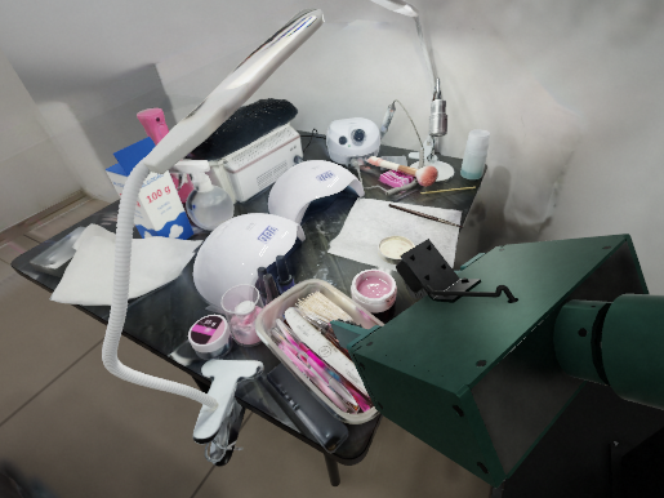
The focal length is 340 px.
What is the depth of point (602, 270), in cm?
17.7
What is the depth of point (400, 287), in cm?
54.4
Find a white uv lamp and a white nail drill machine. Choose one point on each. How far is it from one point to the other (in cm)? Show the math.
White uv lamp: at (239, 244), depth ≈ 51.0 cm
White nail drill machine: at (356, 130), depth ≈ 80.9 cm
Offset in the image plane ≈ 32.9 cm
Depth offset = 80.9 - 51.0 = 29.9 cm
Total distance = √(offset in the image plane² + depth offset²) = √(32.9² + 29.9²) = 44.5 cm
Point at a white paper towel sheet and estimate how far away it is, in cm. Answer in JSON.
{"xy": [364, 241], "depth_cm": 62.8}
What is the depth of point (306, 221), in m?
0.689
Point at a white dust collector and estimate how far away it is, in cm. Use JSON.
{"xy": [275, 147], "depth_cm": 76.6}
